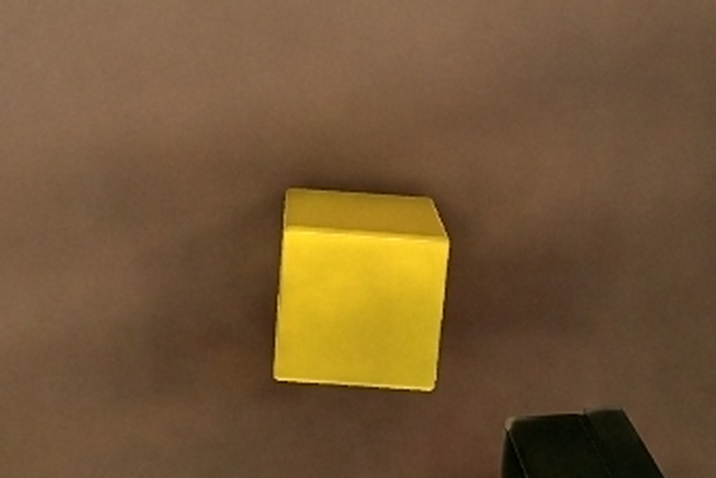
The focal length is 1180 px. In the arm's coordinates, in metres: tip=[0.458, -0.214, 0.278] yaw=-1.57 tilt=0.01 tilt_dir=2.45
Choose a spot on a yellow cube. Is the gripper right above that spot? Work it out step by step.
Yellow cube: at (367, 327)
Going straight down, the gripper lands at: (279, 148)
Error right in the picture ~ 0.024 m
Error up in the picture ~ -0.047 m
Picture right, in the arm's axes = (cos(yaw), sin(yaw)) = (cos(-1.57), sin(-1.57)) = (0.001, -1.000)
Picture up, in the arm's axes = (-sin(yaw), cos(yaw)) = (1.000, 0.001)
Move = error right * picture right + error up * picture up = 0.024 * (0.001, -1.000) + (-0.047) * (1.000, 0.001) = (-0.047, -0.024) m
New position = tip + move = (0.458, -0.214) + (-0.047, -0.024) = (0.411, -0.238) m
Length of the move = sqrt((-0.047)**2 + (-0.024)**2) = 0.053 m
Lined up (within 0.02 m)? 0.053 >= 0.02, so no
